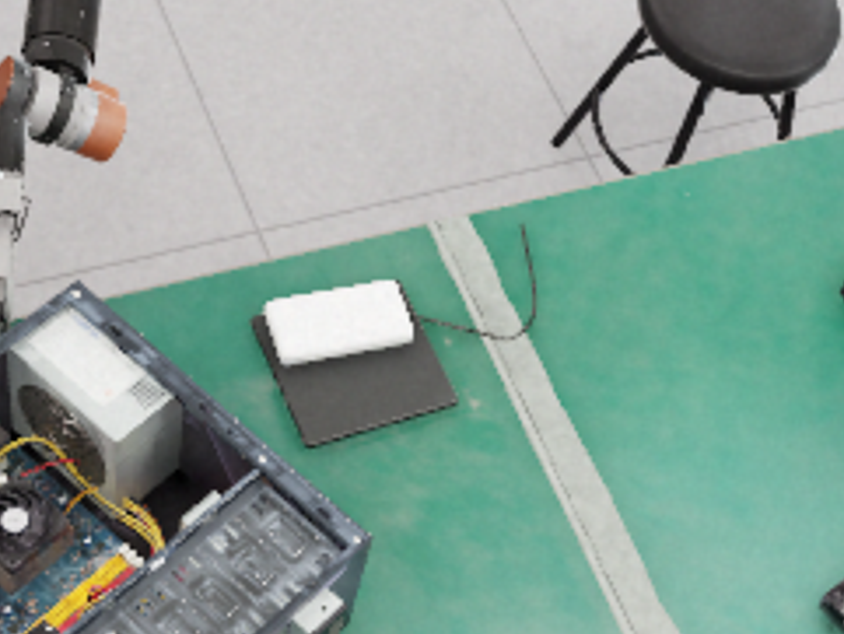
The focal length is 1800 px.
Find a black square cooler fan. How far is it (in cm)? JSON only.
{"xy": [1, 551], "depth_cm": 162.5}
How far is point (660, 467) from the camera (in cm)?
189.2
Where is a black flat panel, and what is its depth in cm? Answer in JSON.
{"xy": [379, 376], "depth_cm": 187.5}
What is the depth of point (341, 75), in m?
3.089
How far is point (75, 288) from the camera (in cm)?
165.8
